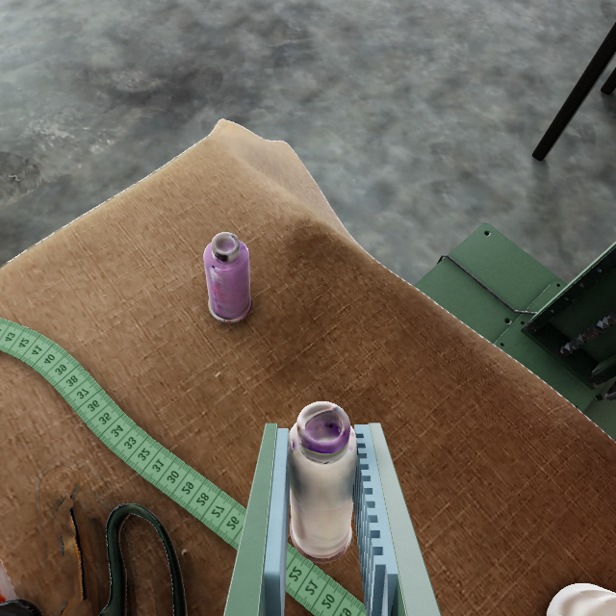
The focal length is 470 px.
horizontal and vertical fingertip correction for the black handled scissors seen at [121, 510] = 9.6 cm left, 9.0 cm down
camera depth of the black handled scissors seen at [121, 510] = 23.5 cm
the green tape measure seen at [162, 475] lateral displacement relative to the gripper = 8.2 cm left
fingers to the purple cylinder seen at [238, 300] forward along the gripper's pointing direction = 14.4 cm
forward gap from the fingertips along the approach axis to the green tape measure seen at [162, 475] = 9.0 cm
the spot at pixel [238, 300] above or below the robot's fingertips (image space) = above
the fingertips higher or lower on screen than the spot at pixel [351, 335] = lower
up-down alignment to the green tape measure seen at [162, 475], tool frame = 8.7 cm down
